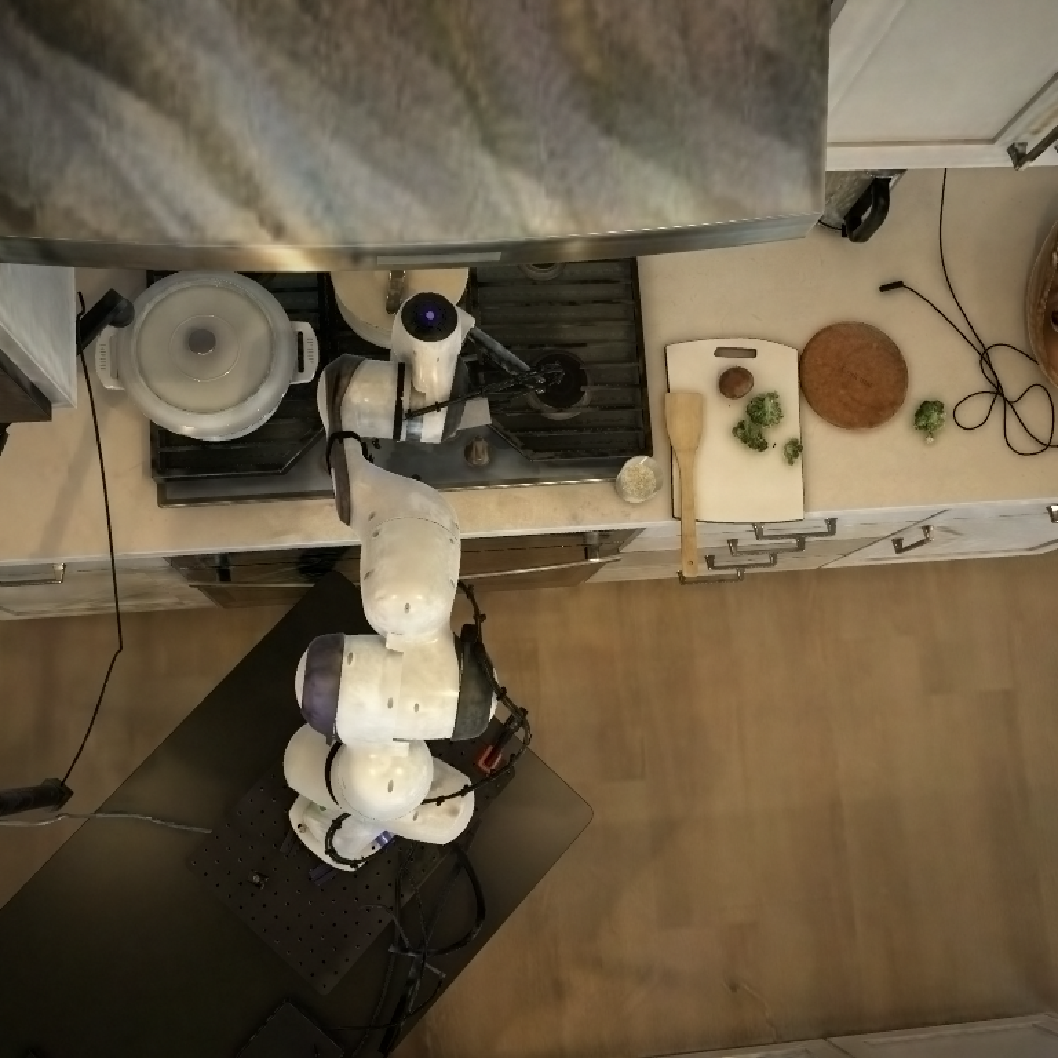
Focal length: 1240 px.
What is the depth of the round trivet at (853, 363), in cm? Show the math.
Physical size ≈ 18.5 cm
Opposite edges: (853, 321), (853, 429)
Apparent size = 429 - 321 = 108 px
Depth = focal length · physical size / apparent size = 1240 · 18.5 / 108 = 212.4 cm
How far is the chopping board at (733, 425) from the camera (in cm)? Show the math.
Physical size ≈ 31.0 cm
Opposite edges: (730, 337), (738, 524)
Apparent size = √((738 - 730)² + (524 - 337)²) = 187 px
Depth = focal length · physical size / apparent size = 1240 · 31.0 / 187 = 205.6 cm
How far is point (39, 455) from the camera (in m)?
1.884
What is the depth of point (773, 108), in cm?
113.8
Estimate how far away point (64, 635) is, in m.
2.750
